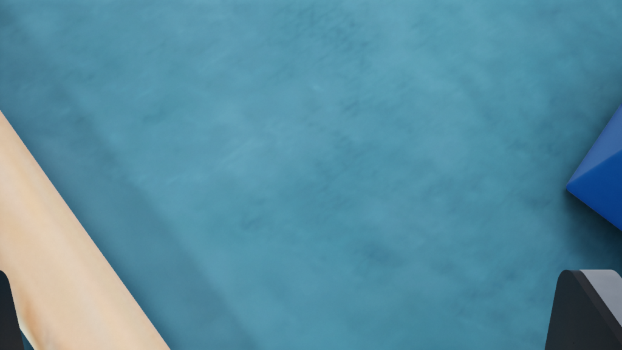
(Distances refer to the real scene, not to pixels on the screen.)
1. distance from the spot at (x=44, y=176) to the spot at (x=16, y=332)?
0.078 m.
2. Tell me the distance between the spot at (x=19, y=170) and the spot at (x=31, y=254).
0.024 m.
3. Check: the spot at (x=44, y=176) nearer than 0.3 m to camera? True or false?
True.
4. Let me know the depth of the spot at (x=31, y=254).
0.154 m.
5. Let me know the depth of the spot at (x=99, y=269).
0.161 m.
